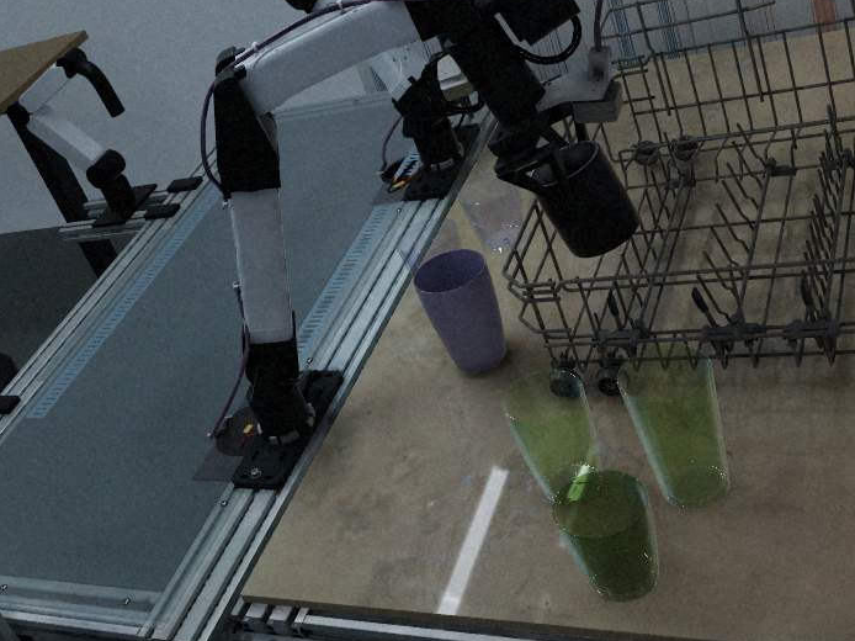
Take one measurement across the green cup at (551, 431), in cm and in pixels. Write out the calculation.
Physical span ~ 7.5 cm
Opposite edges: (519, 448), (590, 413)
Apparent span = sqrt((590 - 519)**2 + (448 - 413)**2) = 79 px
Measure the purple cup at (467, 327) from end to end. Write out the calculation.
Physical span ~ 14.5 cm
Opposite edges: (443, 252), (482, 371)
Apparent span = sqrt((482 - 443)**2 + (371 - 252)**2) = 125 px
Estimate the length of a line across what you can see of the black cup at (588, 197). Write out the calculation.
Physical span ~ 8.1 cm
Opposite edges: (550, 221), (619, 180)
Apparent span = sqrt((619 - 550)**2 + (221 - 180)**2) = 80 px
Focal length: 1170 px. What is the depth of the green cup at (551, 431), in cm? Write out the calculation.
Depth = focal length * physical span / apparent span = 1170 * 7.5 / 79 = 111.1 cm
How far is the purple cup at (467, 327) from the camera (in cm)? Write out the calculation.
Depth = focal length * physical span / apparent span = 1170 * 14.5 / 125 = 135.7 cm
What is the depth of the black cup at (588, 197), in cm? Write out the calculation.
Depth = focal length * physical span / apparent span = 1170 * 8.1 / 80 = 118.5 cm
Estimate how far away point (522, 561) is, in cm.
110.5
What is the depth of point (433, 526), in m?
1.190
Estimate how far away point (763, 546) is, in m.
1.013
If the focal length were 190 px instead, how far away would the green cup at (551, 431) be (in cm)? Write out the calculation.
Depth = focal length * physical span / apparent span = 190 * 7.5 / 79 = 18.0 cm
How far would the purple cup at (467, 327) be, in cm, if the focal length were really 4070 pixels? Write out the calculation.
Depth = focal length * physical span / apparent span = 4070 * 14.5 / 125 = 472.1 cm
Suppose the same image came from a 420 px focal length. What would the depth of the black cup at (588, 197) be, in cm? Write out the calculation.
Depth = focal length * physical span / apparent span = 420 * 8.1 / 80 = 42.5 cm
